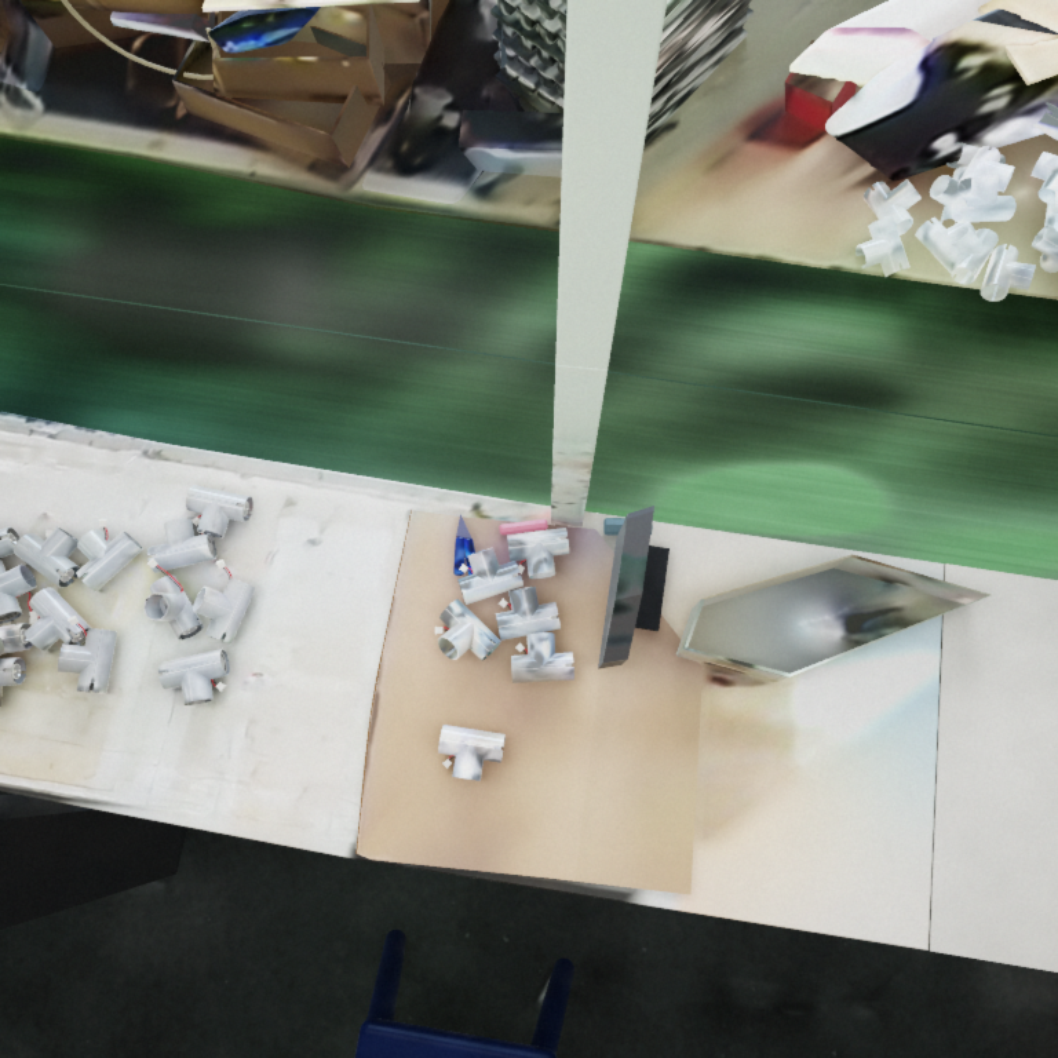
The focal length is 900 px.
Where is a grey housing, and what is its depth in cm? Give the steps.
Location: (53, 562)
Edges: (38, 571), (67, 532)
Apparent span = √((67 − 38)² + (571 − 532)²) = 49 px
True span ≈ 5.6 cm
Depth = focal length × true span ÷ apparent span = 900 × 5.6 ÷ 49 = 102.9 cm
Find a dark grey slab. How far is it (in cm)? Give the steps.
Location: (631, 573)
Edges: (627, 659), (648, 507)
Apparent span = √((648 − 627)² + (659 − 507)²) = 153 px
True span ≈ 16.8 cm
Depth = focal length × true span ÷ apparent span = 900 × 16.8 ÷ 153 = 98.8 cm
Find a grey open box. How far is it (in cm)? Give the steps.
Location: (776, 616)
Edges: (681, 657), (942, 579)
Apparent span = √((942 − 681)² + (657 − 579)²) = 272 px
True span ≈ 31.8 cm
Depth = focal length × true span ÷ apparent span = 900 × 31.8 ÷ 272 = 105.2 cm
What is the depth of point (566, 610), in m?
1.09
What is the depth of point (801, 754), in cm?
105.1
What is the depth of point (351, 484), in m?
1.14
